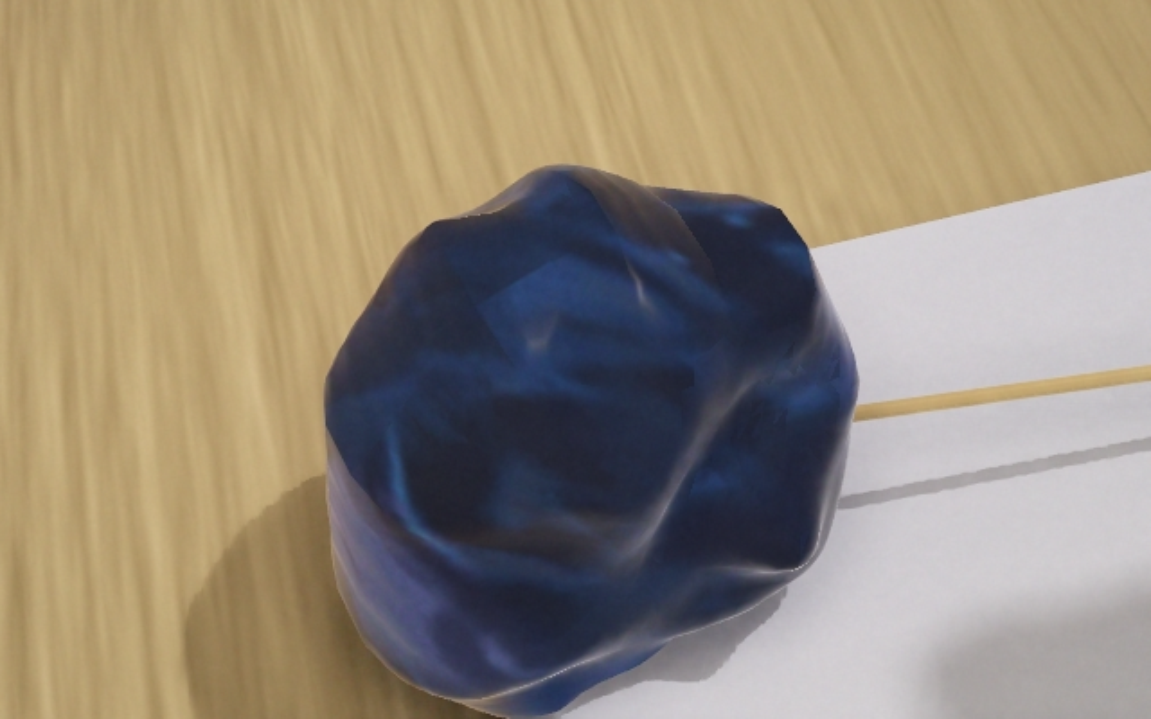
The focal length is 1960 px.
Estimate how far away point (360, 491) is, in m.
0.269
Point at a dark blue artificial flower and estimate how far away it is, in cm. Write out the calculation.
Pixel: (606, 488)
Endpoints: (577, 165), (796, 578)
Apparent size = √((796 − 577)² + (578 − 165)²) = 467 px
True size ≈ 6.7 cm
Depth = focal length × true size ÷ apparent size = 1960 × 6.7 ÷ 467 = 28.1 cm
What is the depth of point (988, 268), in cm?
34.5
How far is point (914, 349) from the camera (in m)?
0.336
